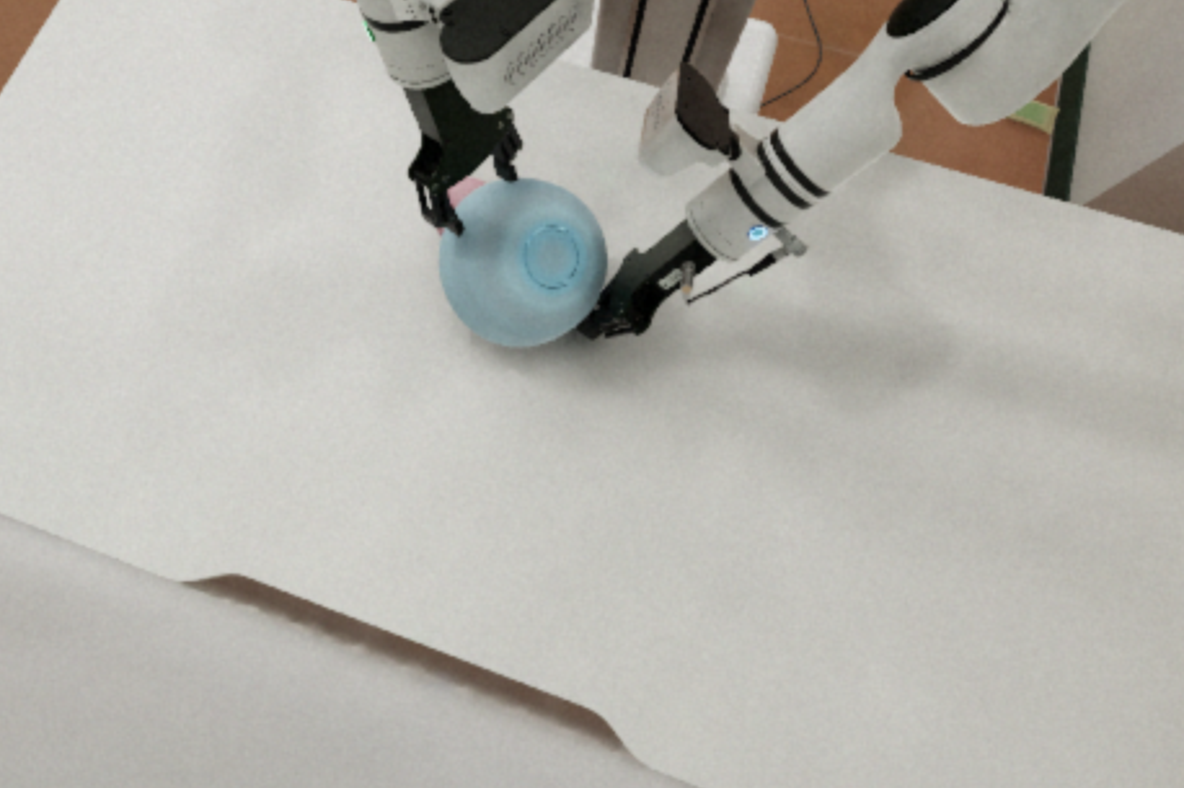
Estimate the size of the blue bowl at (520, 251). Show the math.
Actual size ≈ 13.9 cm
Opposite edges: (523, 178), (523, 346)
Apparent size = 346 - 178 = 168 px
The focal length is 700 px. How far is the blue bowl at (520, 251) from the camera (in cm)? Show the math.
Depth = focal length × actual size / apparent size = 700 × 13.9 / 168 = 57.9 cm
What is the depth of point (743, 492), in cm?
60.3
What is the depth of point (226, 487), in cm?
61.3
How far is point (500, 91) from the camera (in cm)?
36.5
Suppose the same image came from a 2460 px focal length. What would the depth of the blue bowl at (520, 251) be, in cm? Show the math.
Depth = focal length × actual size / apparent size = 2460 × 13.9 / 168 = 203.5 cm
